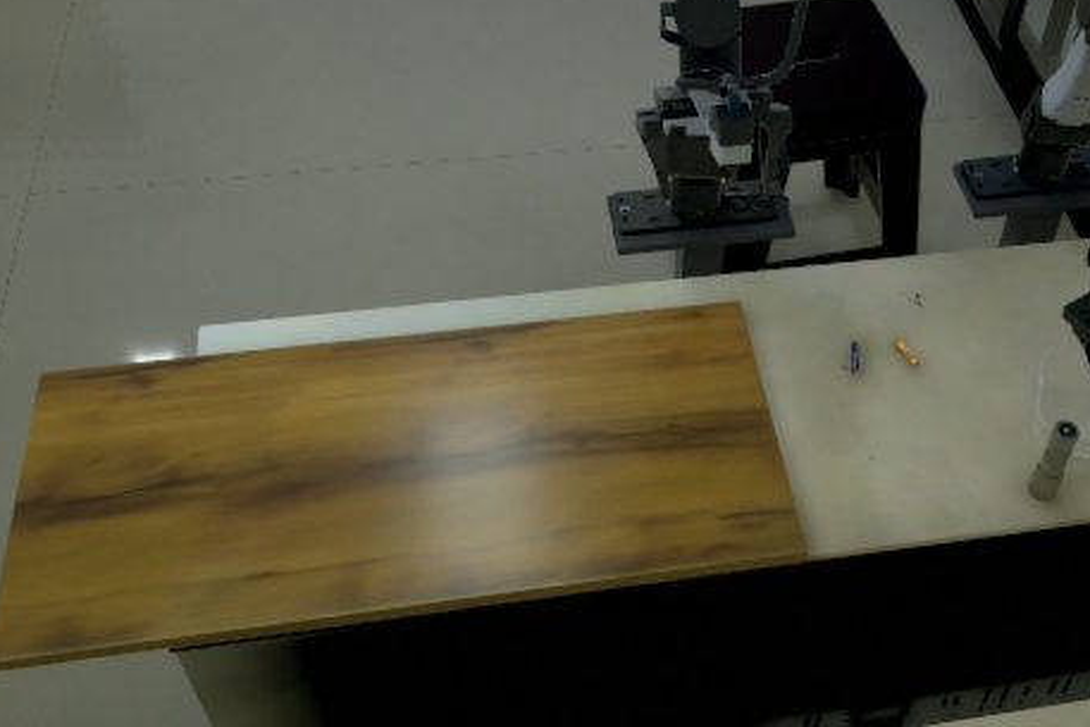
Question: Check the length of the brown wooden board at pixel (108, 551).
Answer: 0.77 metres

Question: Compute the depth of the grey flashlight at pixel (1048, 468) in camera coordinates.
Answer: 1.37 metres

